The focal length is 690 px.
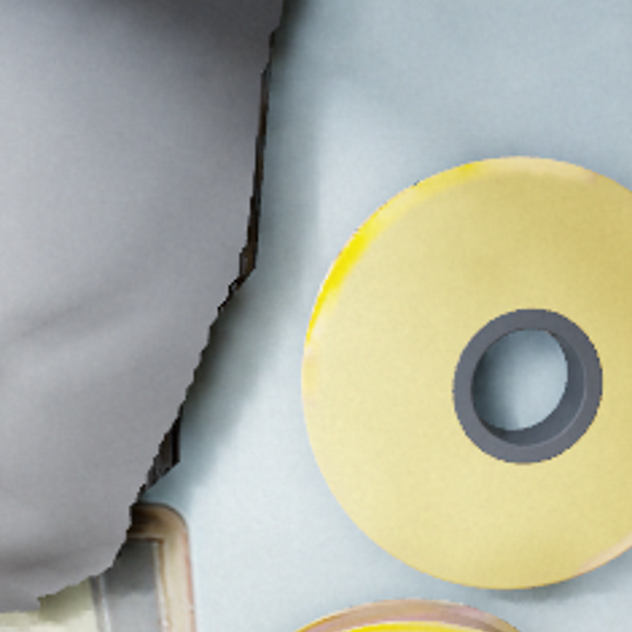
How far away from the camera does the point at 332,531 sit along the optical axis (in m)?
0.199

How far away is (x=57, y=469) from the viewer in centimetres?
17.3

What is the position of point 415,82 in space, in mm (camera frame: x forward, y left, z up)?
(182, -27, 65)

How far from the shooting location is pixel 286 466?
19.6 centimetres

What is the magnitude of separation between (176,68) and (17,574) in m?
0.151

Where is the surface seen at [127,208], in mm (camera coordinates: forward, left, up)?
(161, 45, 27)

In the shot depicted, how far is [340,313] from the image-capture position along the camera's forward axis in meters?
0.175

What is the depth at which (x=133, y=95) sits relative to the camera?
15.9 centimetres

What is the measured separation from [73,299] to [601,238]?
0.135 meters

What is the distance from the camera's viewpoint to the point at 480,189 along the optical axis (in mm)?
170

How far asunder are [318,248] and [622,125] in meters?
0.096

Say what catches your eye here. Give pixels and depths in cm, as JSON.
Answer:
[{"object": "ribbon spool", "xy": [496, 256], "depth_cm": 17.2}]

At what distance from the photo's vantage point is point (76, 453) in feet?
0.568

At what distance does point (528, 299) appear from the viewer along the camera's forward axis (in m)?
0.174

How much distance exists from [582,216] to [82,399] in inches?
5.42
